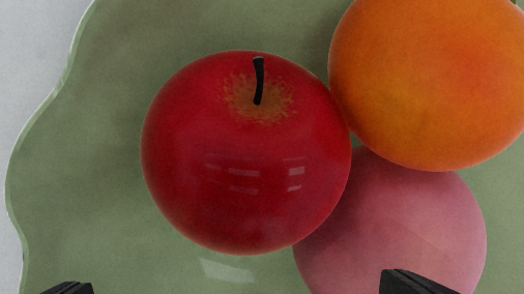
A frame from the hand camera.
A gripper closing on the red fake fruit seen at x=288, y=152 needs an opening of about 2.9 in.
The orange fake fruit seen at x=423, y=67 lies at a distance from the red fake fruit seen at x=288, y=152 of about 1.9 in.
